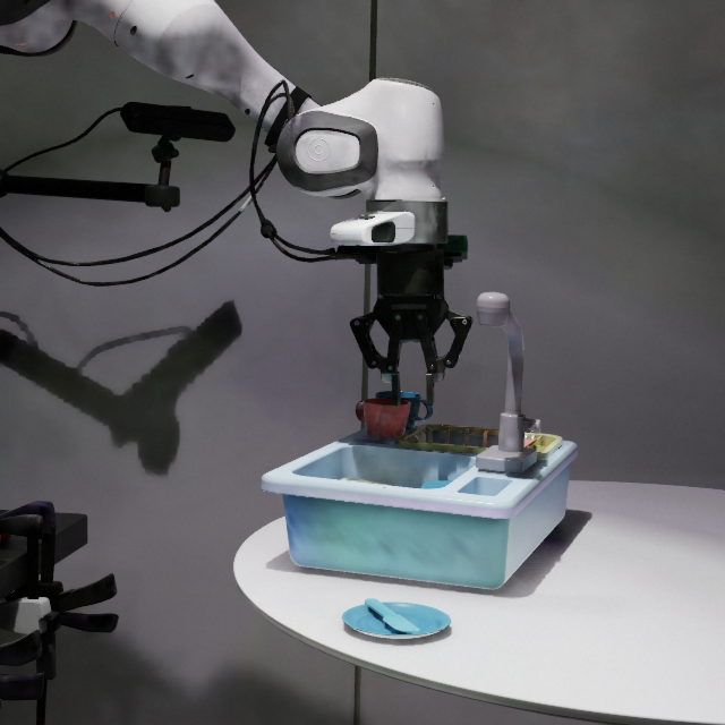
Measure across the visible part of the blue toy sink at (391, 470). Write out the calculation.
Real size: about 28.8 cm
Endpoints: (284, 464), (551, 480)
Apparent size = sqrt((551 - 284)^2 + (480 - 464)^2) = 267 px
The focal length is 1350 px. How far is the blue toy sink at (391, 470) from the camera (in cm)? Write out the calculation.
Distance from the camera = focal length * real size / apparent size = 1350 * 28.8 / 267 = 145.6 cm
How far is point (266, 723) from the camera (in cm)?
230.1
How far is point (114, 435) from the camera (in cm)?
225.8
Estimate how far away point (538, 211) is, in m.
2.174
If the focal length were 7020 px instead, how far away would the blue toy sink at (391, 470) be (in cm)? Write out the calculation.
Distance from the camera = focal length * real size / apparent size = 7020 * 28.8 / 267 = 757.2 cm
